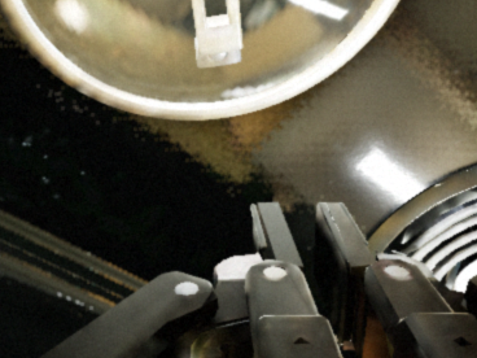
Operator: How far is the spot at (386, 177) laterally from where the fingertips are? Round it. Reply in plain English.
Robot: Seen from the wrist camera, the spot at (386, 177) is offset from the fingertips by 3 inches right.
Operator: How far forward of the tool tip is the spot at (386, 177), along the tool axis? Round it. Reply in plain English.
Robot: The forward distance from the fingertips along the approach axis to the spot at (386, 177) is 7 inches.
